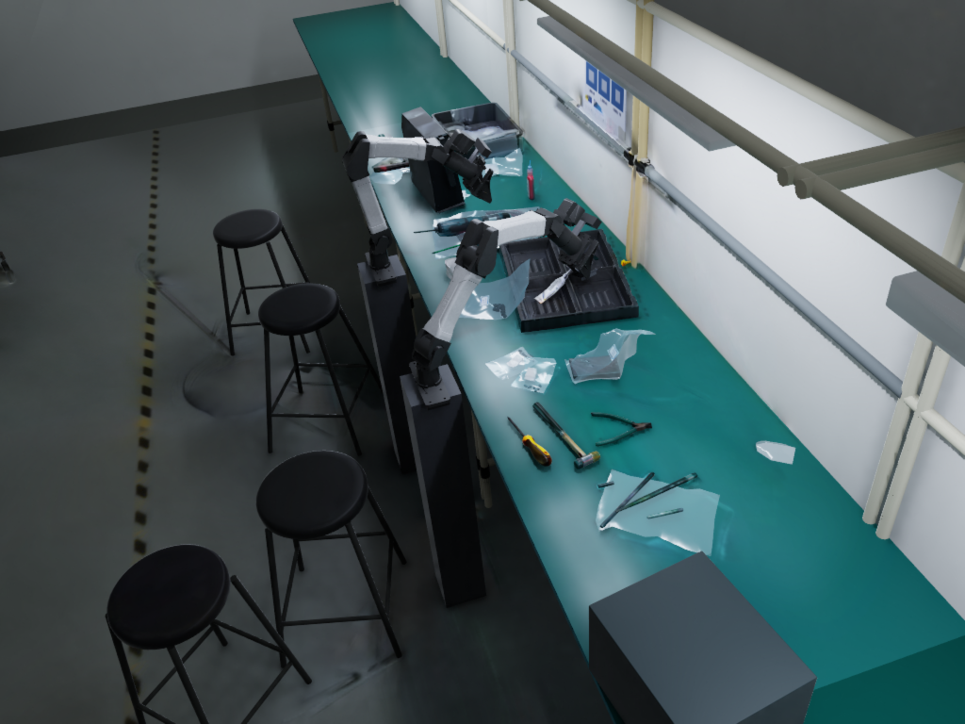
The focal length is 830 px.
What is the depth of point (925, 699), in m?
1.469
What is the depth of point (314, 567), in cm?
293.9
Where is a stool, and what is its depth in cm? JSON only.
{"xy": [306, 309], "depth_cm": 314.5}
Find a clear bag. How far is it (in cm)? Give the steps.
Location: (693, 526)
Edge pixels: (601, 498), (714, 524)
Span in the image = √((714 − 601)² + (524 − 498)²) = 116 px
Physical span ≈ 25.4 cm
Distance from the camera = focal length × physical span / span in the image = 830 × 25.4 / 116 = 181.7 cm
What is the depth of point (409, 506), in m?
3.129
